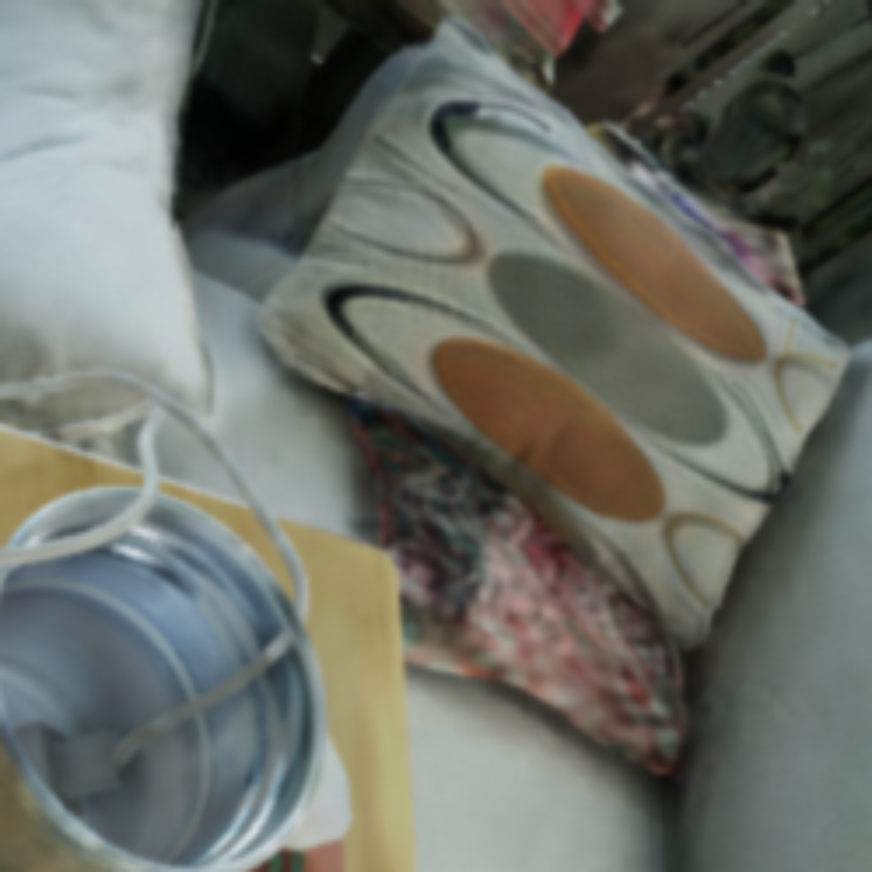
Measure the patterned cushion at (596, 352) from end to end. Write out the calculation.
Real size ≈ 45.4 cm
Edges: (343, 172), (784, 486)
Size in the image = √((784 - 343)² + (486 - 172)²) = 541 px
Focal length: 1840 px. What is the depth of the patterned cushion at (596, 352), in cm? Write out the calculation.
Depth = focal length · real size / size in the image = 1840 · 45.4 / 541 = 154.4 cm
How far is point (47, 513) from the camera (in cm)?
42.8
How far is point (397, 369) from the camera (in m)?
1.415
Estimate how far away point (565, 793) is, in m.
1.466
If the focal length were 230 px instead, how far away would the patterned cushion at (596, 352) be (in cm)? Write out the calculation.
Depth = focal length · real size / size in the image = 230 · 45.4 / 541 = 19.3 cm
